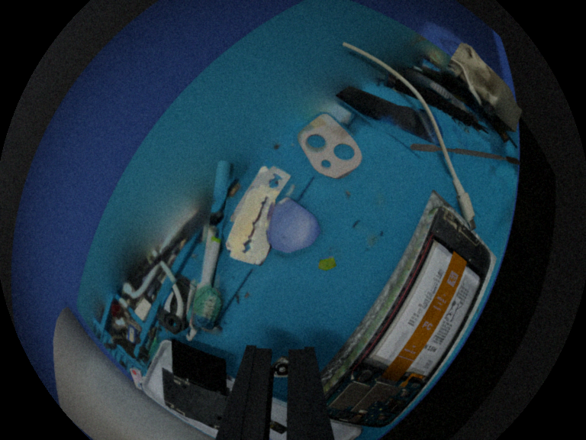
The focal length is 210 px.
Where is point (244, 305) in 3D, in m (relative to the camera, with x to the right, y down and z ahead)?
(-0.028, 0.049, 0.110)

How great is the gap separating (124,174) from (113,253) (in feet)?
0.197

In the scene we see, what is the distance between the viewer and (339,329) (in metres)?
0.108

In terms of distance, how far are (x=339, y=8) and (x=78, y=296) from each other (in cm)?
39.6

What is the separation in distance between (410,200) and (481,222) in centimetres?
7.7

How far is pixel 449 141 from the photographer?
12.1cm

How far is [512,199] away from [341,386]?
0.725 feet

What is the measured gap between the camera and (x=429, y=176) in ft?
0.386

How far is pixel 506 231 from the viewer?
114 millimetres

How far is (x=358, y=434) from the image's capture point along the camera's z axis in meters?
0.092

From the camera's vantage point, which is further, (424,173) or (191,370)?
(424,173)

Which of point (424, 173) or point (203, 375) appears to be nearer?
point (203, 375)

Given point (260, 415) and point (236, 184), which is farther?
point (236, 184)

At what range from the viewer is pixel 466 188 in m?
0.117

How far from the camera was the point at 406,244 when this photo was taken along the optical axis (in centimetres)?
11.3

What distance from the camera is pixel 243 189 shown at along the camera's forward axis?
11.6 centimetres

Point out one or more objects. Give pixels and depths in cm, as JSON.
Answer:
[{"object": "opened phone", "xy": [412, 343], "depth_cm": 9.6}, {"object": "black precision screwdriver", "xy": [455, 110], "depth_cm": 11.3}, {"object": "razor blade", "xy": [265, 187], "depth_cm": 11.4}, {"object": "black phone midframe plate", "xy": [198, 371], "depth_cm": 9.5}, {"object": "toothbrush", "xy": [211, 302], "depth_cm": 9.9}]

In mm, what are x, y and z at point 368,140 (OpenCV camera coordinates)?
(48, -51, 119)
